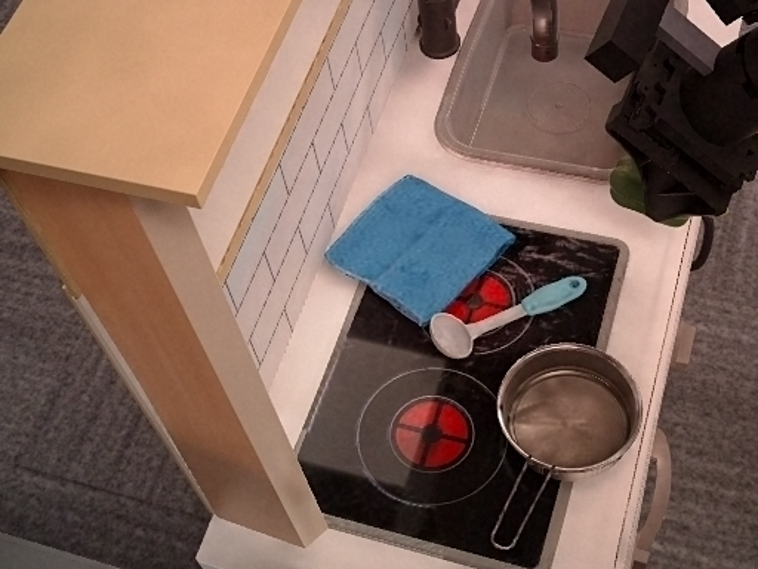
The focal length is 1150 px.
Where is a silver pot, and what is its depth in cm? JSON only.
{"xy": [551, 406], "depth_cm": 81.8}
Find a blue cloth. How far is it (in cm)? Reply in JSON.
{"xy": [433, 261], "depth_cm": 89.0}
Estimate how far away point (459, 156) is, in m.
0.952
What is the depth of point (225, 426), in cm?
63.6
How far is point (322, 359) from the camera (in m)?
0.868
